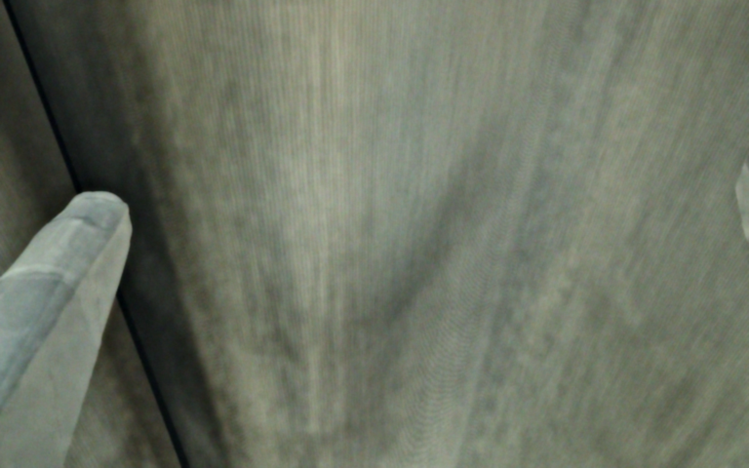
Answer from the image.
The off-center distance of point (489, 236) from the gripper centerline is 39 mm right.
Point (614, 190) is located 214 mm from the end effector's fingertips.
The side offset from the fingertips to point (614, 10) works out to 78 mm right.
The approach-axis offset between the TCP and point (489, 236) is 129 mm.
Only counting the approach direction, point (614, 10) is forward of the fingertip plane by 153 mm.
